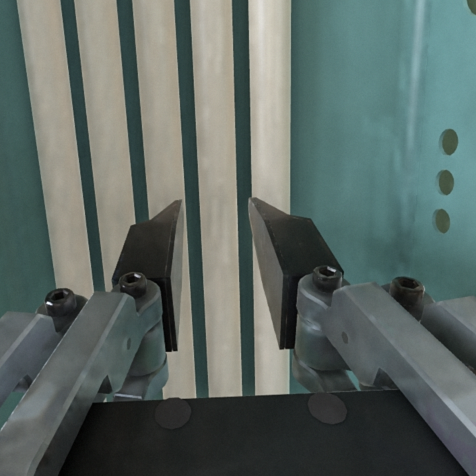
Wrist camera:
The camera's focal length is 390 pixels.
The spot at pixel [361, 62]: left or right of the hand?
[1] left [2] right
[2] right

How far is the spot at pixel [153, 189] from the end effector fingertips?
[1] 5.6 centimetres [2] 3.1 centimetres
[2] 3.1 centimetres

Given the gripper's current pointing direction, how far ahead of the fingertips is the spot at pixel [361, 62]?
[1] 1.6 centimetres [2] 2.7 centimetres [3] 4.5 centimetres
[3] 4.5 centimetres

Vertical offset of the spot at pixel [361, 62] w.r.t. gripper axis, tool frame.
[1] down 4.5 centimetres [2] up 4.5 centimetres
[2] up 4.5 centimetres

